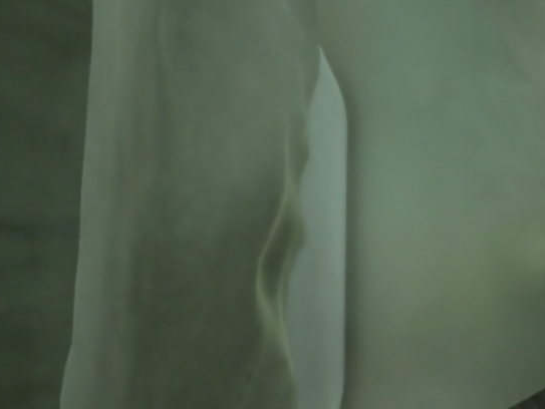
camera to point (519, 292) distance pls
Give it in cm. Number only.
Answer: 38.4
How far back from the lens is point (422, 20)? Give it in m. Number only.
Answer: 0.410
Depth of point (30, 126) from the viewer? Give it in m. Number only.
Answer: 0.387
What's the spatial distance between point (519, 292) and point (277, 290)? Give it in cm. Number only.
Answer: 20.7
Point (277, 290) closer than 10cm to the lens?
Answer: no
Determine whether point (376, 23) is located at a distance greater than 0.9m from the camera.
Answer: no
